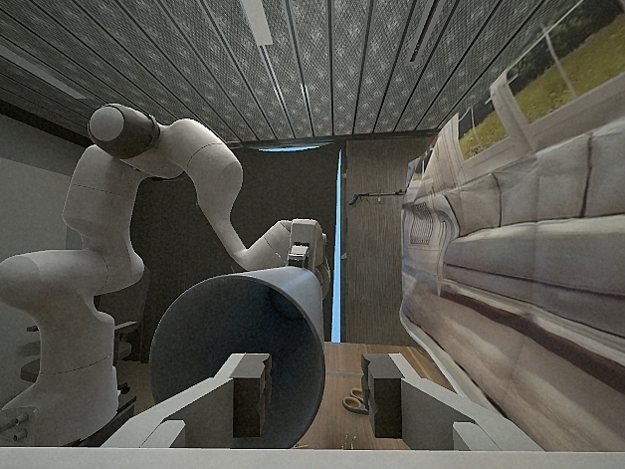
<question>Point (71, 25) is how far from the camera?</question>
<answer>About 106.2 centimeters.</answer>
<question>What's the z-distance of point (431, 235) from the camera?</question>
<answer>About 83.3 centimeters.</answer>
<question>Depth to point (538, 369), please.</question>
<answer>About 39.1 centimeters.</answer>
<question>What's the distance from my viewpoint to point (586, 340)?</question>
<answer>About 30.6 centimeters.</answer>
<question>Give the depth of point (429, 249) relative to the camera.</question>
<answer>About 83.2 centimeters.</answer>
<question>So which is further, point (273, 427) or point (532, 127)?</question>
<answer>Point (532, 127).</answer>
<question>What's the 3D distance point (538, 369) to point (532, 127)?</question>
<answer>About 48.1 centimeters.</answer>
<question>Give me the direct distance from point (71, 25) to point (273, 427).</question>
<answer>About 196.4 centimeters.</answer>
